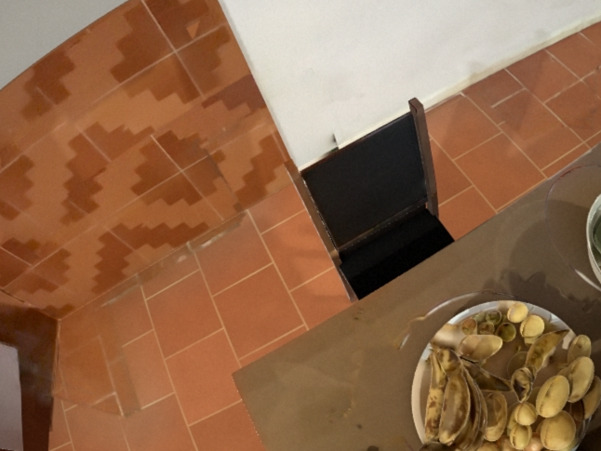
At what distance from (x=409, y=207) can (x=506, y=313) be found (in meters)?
0.45

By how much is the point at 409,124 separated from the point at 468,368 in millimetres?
520

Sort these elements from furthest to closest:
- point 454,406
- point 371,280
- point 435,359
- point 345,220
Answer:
1. point 371,280
2. point 345,220
3. point 435,359
4. point 454,406

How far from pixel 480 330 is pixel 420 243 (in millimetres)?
459

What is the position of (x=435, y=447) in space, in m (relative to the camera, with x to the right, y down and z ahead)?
(0.187, 0.308, 0.545)

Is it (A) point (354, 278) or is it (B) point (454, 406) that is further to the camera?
(A) point (354, 278)

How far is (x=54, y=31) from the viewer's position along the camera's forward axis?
97.3 cm

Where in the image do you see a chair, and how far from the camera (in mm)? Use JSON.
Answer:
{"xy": [379, 209], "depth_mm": 1063}

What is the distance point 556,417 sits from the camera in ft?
1.78

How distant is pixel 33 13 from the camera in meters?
0.91

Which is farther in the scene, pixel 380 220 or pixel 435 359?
pixel 380 220

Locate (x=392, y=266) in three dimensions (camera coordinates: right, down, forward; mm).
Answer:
(236, 105, 1126)

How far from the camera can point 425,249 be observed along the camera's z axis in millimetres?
1124

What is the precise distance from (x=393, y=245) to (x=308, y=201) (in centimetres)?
32.0

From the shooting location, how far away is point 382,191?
1.02m

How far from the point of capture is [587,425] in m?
0.57

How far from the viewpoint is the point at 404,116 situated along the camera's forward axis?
0.90 meters

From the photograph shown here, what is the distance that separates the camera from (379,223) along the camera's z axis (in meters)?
1.10
